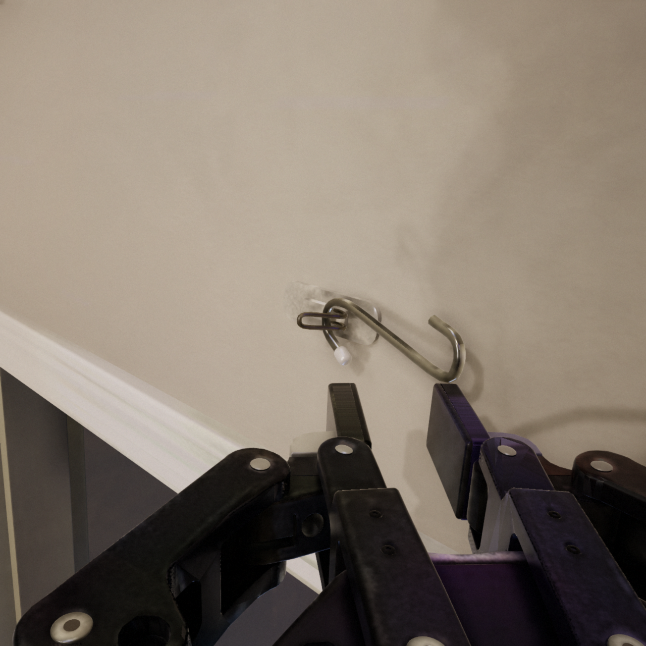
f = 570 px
The spot at pixel (488, 641) sits 8.0 cm from the camera.
Of the spot at pixel (103, 507) and the metal hook @ (386, 333), the more remote from the camera is the spot at pixel (103, 507).
Of the two, the spot at pixel (445, 551) and the spot at pixel (250, 615), the one nearest the camera is the spot at pixel (445, 551).
In the comparison between the spot at pixel (337, 187) and the spot at pixel (114, 200), the closer to the camera is the spot at pixel (337, 187).
Taking depth into account, the spot at pixel (337, 187) and the metal hook @ (386, 333) are 6.7 cm apart.
The spot at pixel (533, 20) appears at a camera distance of 17.3 cm.
